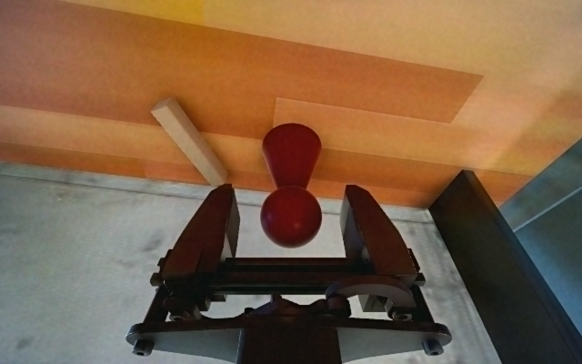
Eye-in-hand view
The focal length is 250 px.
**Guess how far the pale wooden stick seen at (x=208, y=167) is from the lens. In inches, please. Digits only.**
6.3

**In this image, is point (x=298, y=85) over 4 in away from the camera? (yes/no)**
yes

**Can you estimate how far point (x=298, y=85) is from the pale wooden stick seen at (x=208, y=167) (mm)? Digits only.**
77

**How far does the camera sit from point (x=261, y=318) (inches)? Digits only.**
2.9

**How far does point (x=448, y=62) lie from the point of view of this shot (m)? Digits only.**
0.125

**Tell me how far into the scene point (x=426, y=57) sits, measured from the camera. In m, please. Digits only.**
0.123

